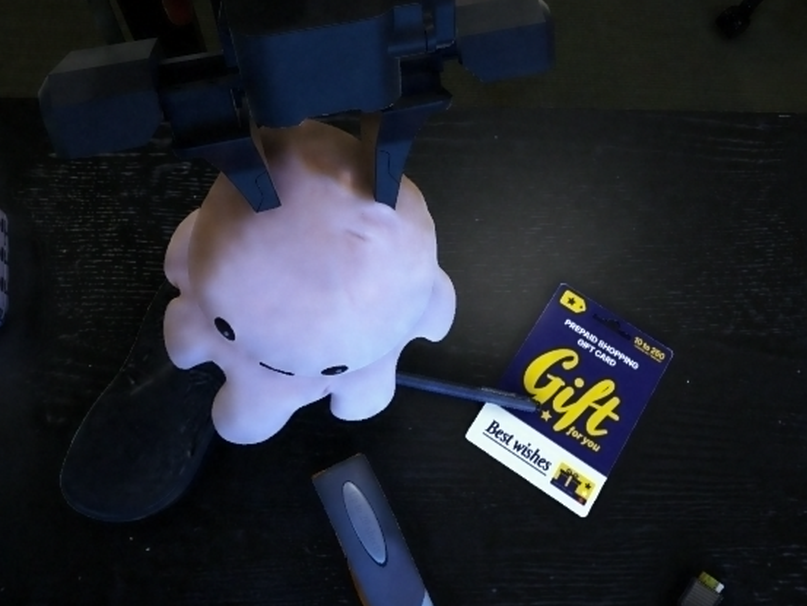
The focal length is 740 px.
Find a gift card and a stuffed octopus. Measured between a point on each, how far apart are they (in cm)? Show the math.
Gift card: pixel (587, 428), depth: about 49.4 cm
Stuffed octopus: pixel (304, 303), depth: about 30.1 cm
Offset across the image: about 18.4 cm
Depth offset = 49.4 - 30.1 = 19.3 cm
Total distance = sqrt(offset across the image^2 + depth offset^2) = sqrt(18.4^2 + 19.3^2) = 26.7 cm
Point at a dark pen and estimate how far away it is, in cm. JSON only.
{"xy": [412, 378], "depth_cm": 48.9}
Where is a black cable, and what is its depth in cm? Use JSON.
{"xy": [693, 605], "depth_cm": 45.0}
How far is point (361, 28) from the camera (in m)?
0.206
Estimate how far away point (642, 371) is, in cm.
51.1
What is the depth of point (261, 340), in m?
0.309
